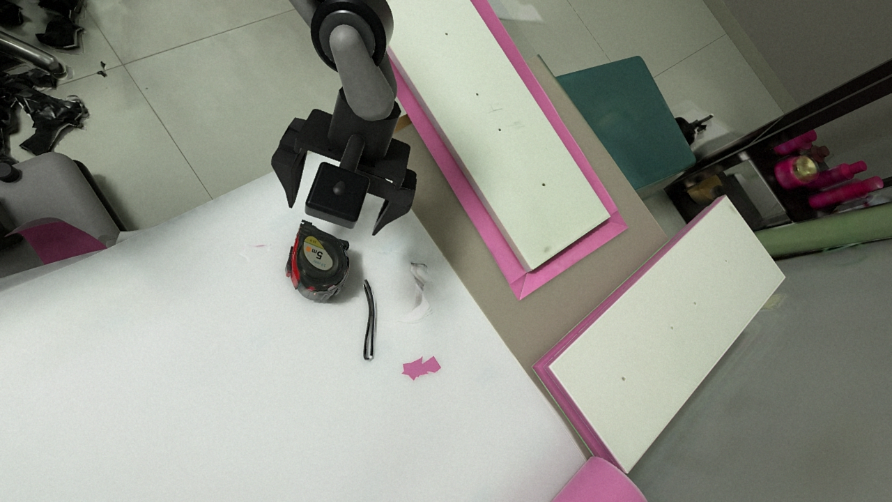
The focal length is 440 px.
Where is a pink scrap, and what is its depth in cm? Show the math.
Position in the image: (416, 368)
Edges: (401, 374), (436, 361)
Size in the image = √((436 - 401)² + (374 - 361)²) = 37 px
True size ≈ 4.7 cm
Distance = focal length × true size / size in the image = 440 × 4.7 / 37 = 55.9 cm
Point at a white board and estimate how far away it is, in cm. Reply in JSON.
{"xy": [493, 160], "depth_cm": 64.5}
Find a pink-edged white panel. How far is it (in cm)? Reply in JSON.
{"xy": [543, 376], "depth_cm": 58.8}
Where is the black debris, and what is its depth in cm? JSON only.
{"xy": [44, 108], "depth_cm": 120.2}
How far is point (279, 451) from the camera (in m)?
0.485
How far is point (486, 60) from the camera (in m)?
0.687
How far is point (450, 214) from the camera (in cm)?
62.2
